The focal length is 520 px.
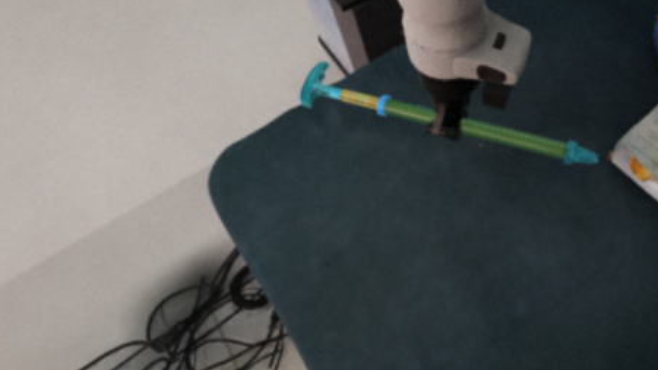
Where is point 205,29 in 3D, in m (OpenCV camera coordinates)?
(-0.428, -0.578, 2.045)

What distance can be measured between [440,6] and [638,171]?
38.1cm

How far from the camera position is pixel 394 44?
1028 millimetres

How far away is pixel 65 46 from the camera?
2.165 meters

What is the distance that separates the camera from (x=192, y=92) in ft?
6.296

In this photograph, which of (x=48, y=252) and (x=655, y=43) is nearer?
(x=655, y=43)

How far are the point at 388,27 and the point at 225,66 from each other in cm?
106.4

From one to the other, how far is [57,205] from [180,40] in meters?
0.656

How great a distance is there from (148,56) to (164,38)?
0.087 m

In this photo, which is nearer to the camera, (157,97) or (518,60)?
(518,60)

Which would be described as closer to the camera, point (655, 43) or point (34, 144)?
point (655, 43)

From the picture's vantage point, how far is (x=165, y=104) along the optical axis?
192.3 cm

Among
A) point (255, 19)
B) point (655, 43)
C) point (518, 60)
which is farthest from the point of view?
point (255, 19)

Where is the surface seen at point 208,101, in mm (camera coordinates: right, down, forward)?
(-372, -287, 1885)

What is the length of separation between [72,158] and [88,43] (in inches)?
19.54

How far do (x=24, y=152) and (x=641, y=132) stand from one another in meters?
1.891

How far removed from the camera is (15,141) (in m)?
2.001

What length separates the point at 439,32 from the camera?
0.464 m

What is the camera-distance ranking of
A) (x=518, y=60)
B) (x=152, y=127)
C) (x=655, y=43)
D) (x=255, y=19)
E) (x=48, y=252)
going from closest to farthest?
1. (x=518, y=60)
2. (x=655, y=43)
3. (x=48, y=252)
4. (x=152, y=127)
5. (x=255, y=19)

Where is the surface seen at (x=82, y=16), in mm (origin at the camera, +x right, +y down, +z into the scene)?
(-885, -653, 2222)

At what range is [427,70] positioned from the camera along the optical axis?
0.522 meters

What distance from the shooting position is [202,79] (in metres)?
1.936

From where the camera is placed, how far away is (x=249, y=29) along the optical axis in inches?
78.51
